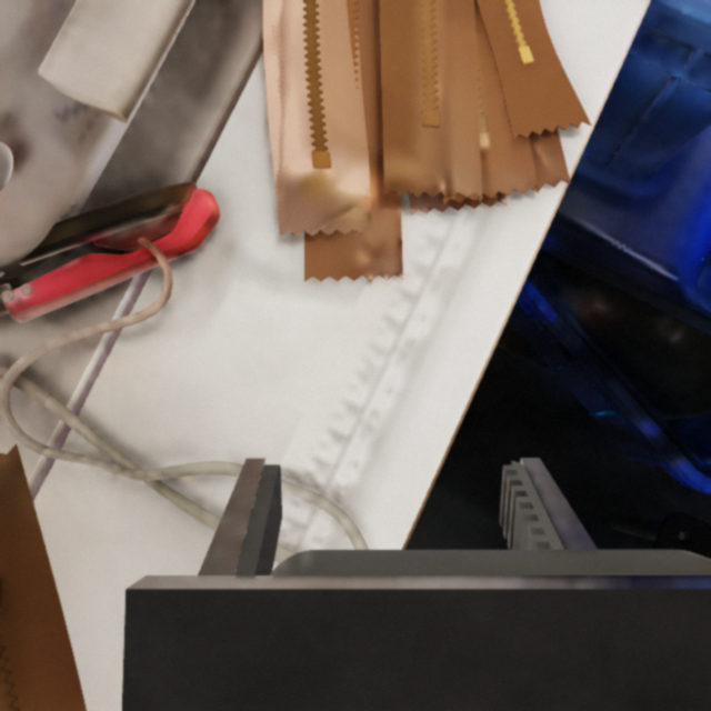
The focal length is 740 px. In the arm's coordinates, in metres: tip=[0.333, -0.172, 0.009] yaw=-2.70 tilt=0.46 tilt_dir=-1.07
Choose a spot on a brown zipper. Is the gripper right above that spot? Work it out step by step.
Brown zipper: pixel (507, 24)
Going straight down, the gripper lands at: (387, 480)
Gap right in the picture: about 0.040 m
Gap up in the picture: about 0.145 m
Picture right, in the arm's axes = (cos(yaw), sin(yaw)) = (cos(-2.70), sin(-2.70)) = (-0.904, -0.427)
Picture up, in the arm's axes = (-sin(yaw), cos(yaw)) = (0.427, -0.904)
Move = gap right * picture right + gap up * picture up = 0.040 * (-0.904, -0.427) + 0.145 * (0.427, -0.904) = (0.026, -0.148) m
New position = tip + move = (0.333, -0.172) + (0.026, -0.148) = (0.359, -0.320) m
Length of the move = sqrt(0.026^2 + (-0.148)^2) = 0.150 m
Lined up (within 0.02 m)? 0.150 >= 0.02, so no
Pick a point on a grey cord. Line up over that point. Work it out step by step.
Grey cord: pixel (41, 350)
Going straight down, the gripper lands at: (387, 480)
Gap right in the picture: about -0.106 m
Gap up in the picture: about 0.040 m
Picture right, in the arm's axes = (cos(yaw), sin(yaw)) = (cos(-2.70), sin(-2.70)) = (-0.904, -0.427)
Picture up, in the arm's axes = (-sin(yaw), cos(yaw)) = (0.427, -0.904)
Move = gap right * picture right + gap up * picture up = -0.106 * (-0.904, -0.427) + 0.040 * (0.427, -0.904) = (0.113, 0.009) m
New position = tip + move = (0.333, -0.172) + (0.113, 0.009) = (0.446, -0.163) m
Length of the move = sqrt(0.113^2 + 0.009^2) = 0.113 m
Already lined up (within 0.02 m)? 0.113 >= 0.02, so no
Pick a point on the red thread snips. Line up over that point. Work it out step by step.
Red thread snips: pixel (119, 226)
Going straight down, the gripper lands at: (387, 480)
Gap right in the picture: about -0.083 m
Gap up in the picture: about 0.079 m
Picture right, in the arm's axes = (cos(yaw), sin(yaw)) = (cos(-2.70), sin(-2.70)) = (-0.904, -0.427)
Picture up, in the arm's axes = (-sin(yaw), cos(yaw)) = (0.427, -0.904)
Move = gap right * picture right + gap up * picture up = -0.083 * (-0.904, -0.427) + 0.079 * (0.427, -0.904) = (0.109, -0.036) m
New position = tip + move = (0.333, -0.172) + (0.109, -0.036) = (0.442, -0.208) m
Length of the move = sqrt(0.109^2 + (-0.036)^2) = 0.115 m
Already lined up (within 0.02 m)? 0.115 >= 0.02, so no
